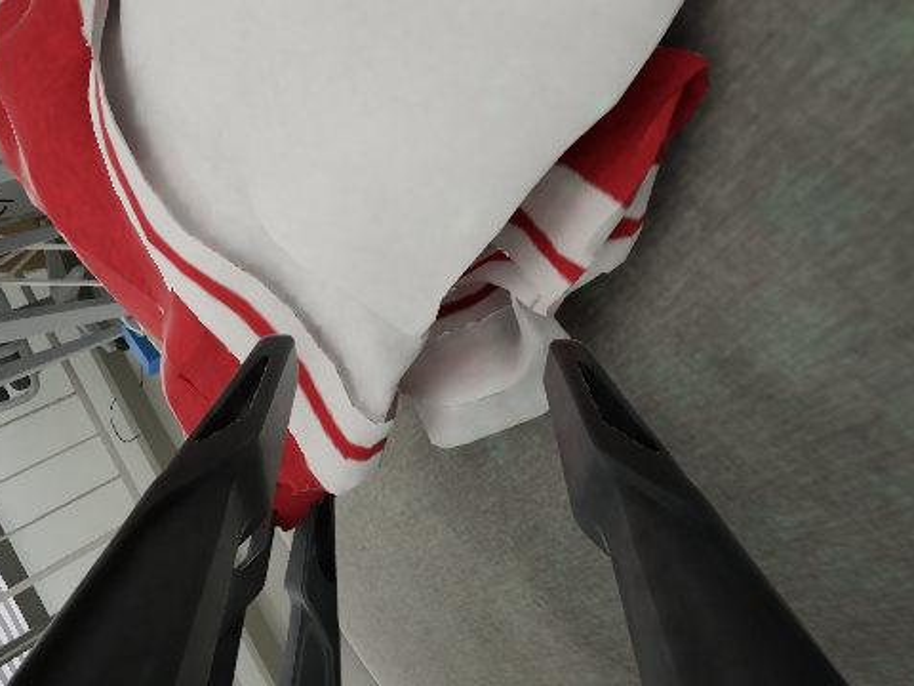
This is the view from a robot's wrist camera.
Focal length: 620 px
Q: Tell me the distance between the camera and the surface at (393, 679). Give it in millimeters.
A: 439 mm
Q: Along the approach axis only, how far from the fingertips to the surface at (880, 52), in millimeters?
A: 19 mm
Q: What's the distance from my viewpoint to the surface at (631, 0), in millimeters?
A: 85 mm
Q: What direction, left or right, puts the gripper in line with the surface at (631, 0)?
A: Right
